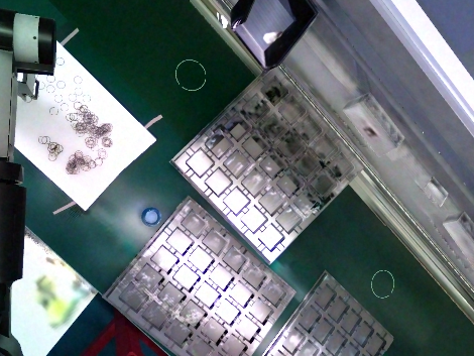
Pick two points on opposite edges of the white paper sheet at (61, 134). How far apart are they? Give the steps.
True size ≈ 22.5 cm
Edge pixels: (33, 164), (106, 90)
Size in pixels = √((106 − 33)² + (164 − 90)²) = 104 px
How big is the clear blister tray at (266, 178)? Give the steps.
True size ≈ 35.0 cm
Edge pixels: (220, 111), (319, 213)
Size in pixels = √((319 − 220)² + (213 − 111)²) = 142 px
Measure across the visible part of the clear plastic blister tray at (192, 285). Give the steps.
True size ≈ 36.6 cm
Edge pixels: (144, 245), (259, 343)
Size in pixels = √((259 − 144)² + (343 − 245)²) = 151 px
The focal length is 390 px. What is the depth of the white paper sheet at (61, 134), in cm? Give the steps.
Distance = focal length × true size ÷ size in pixels = 390 × 22.5 ÷ 104 = 84.4 cm
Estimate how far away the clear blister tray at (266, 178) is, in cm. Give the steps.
Distance = focal length × true size ÷ size in pixels = 390 × 35.0 ÷ 142 = 96.1 cm
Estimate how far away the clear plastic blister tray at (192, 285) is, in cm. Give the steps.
Distance = focal length × true size ÷ size in pixels = 390 × 36.6 ÷ 151 = 94.5 cm
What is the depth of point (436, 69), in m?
0.47
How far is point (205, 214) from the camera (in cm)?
91.0
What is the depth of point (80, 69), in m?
0.86
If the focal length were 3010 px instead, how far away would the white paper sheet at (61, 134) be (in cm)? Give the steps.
Distance = focal length × true size ÷ size in pixels = 3010 × 22.5 ÷ 104 = 651.2 cm
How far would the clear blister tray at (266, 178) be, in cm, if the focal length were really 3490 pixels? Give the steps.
Distance = focal length × true size ÷ size in pixels = 3490 × 35.0 ÷ 142 = 860.2 cm
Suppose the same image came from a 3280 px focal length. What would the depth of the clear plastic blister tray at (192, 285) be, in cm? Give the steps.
Distance = focal length × true size ÷ size in pixels = 3280 × 36.6 ÷ 151 = 795.0 cm
